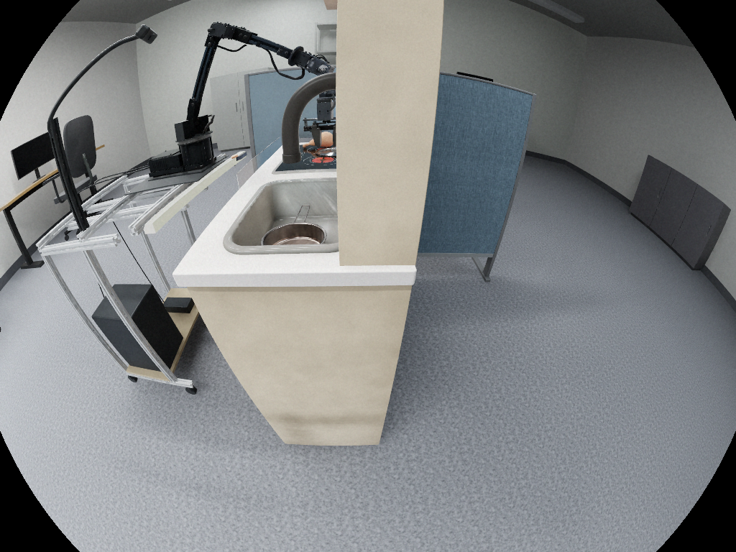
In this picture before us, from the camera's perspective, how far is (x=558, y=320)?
1073 millimetres

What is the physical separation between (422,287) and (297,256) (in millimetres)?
999

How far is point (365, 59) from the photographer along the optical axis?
0.162m

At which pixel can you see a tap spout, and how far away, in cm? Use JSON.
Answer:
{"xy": [288, 122], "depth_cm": 30.4}

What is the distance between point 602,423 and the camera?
0.652 meters

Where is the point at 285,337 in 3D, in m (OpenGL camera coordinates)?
(-0.111, -0.083, -0.353)

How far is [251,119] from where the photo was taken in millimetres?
773

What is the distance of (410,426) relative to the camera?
0.736 meters

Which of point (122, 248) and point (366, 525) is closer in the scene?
point (366, 525)

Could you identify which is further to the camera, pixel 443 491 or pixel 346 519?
pixel 443 491

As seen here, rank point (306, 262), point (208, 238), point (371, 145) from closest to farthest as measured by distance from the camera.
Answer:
point (371, 145) → point (306, 262) → point (208, 238)

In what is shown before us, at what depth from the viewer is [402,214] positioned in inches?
9.84

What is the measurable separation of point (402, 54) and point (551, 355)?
1163 millimetres

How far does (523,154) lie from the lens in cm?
88.6

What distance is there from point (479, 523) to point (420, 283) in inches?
39.38

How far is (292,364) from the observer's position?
39.6 centimetres

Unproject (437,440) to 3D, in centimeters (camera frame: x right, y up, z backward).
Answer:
(20.6, -48.7, -69.8)

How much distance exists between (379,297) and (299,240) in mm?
194
